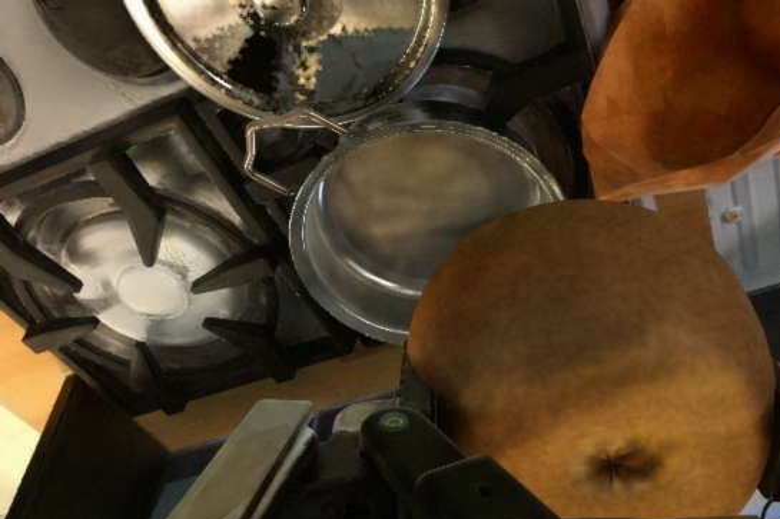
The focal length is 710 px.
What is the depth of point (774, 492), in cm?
13.7
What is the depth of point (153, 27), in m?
0.22
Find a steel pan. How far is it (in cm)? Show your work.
Location: (387, 193)
Edges: (293, 263), (469, 106)
Size in the image = √((469 − 293)² + (263 − 106)²) = 236 px
True size ≈ 8.3 cm
Distance = focal length × true size ÷ size in the image = 710 × 8.3 ÷ 236 = 25.0 cm
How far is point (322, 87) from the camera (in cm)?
23.8
